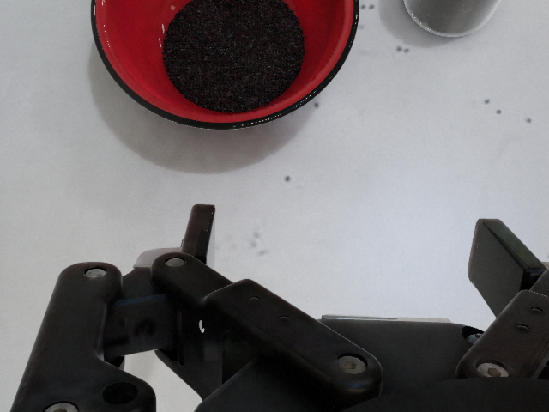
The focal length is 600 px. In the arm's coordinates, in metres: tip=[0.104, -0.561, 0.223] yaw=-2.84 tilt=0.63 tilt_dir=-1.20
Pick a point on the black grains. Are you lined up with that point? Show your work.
Black grains: at (229, 63)
Spot straight below the gripper: (312, 281)
Offset right in the image: about -0.055 m
Offset up in the image: about 0.140 m
Image right, in the arm's axes = (cos(yaw), sin(yaw)) = (cos(-2.84), sin(-2.84)) = (-0.955, -0.297)
Image up, in the arm's axes = (-sin(yaw), cos(yaw)) = (0.297, -0.955)
Move = offset right * image right + offset up * image up = -0.055 * (-0.955, -0.297) + 0.140 * (0.297, -0.955) = (0.094, -0.117) m
Goal = tip + move = (0.104, -0.561) + (0.094, -0.117) = (0.198, -0.678) m
Length of the move = sqrt(0.094^2 + (-0.117)^2) = 0.150 m
Lined up (within 0.02 m)? 0.150 >= 0.02, so no
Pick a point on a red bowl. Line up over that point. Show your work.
Red bowl: at (140, 66)
Spot straight below the gripper: (312, 281)
Offset right in the image: about -0.110 m
Offset up in the image: about 0.131 m
Image right, in the arm's axes = (cos(yaw), sin(yaw)) = (cos(-2.84), sin(-2.84)) = (-0.955, -0.297)
Image up, in the arm's axes = (-sin(yaw), cos(yaw)) = (0.297, -0.955)
Move = offset right * image right + offset up * image up = -0.110 * (-0.955, -0.297) + 0.131 * (0.297, -0.955) = (0.144, -0.092) m
Goal = tip + move = (0.104, -0.561) + (0.144, -0.092) = (0.248, -0.653) m
Length of the move = sqrt(0.144^2 + (-0.092)^2) = 0.171 m
Lined up to begin with (within 0.02 m)? 0.171 >= 0.02, so no
